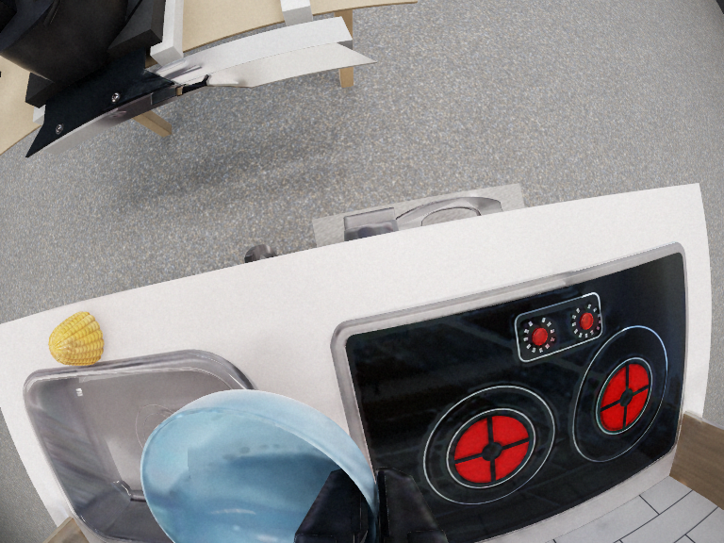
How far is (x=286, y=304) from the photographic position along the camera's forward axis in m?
0.205

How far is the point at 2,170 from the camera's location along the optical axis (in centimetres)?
73.0

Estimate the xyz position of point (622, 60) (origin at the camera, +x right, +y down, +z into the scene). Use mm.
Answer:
(838, -677, 748)

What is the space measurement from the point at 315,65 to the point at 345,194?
56.9 cm

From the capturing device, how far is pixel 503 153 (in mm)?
758

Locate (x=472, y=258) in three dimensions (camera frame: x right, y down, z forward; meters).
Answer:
(0.068, -0.008, 0.205)

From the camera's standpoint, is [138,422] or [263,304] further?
[138,422]

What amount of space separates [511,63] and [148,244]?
104.6 centimetres

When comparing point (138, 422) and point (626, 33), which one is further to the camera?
point (626, 33)

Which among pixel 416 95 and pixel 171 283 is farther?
pixel 416 95

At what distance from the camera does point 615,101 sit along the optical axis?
75.4 centimetres

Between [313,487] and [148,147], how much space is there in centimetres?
92.1

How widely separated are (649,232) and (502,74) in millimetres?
737

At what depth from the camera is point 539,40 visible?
2.442 ft

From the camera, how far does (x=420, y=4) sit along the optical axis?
2.416ft

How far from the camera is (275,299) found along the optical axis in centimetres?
20.4

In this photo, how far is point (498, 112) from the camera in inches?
29.65
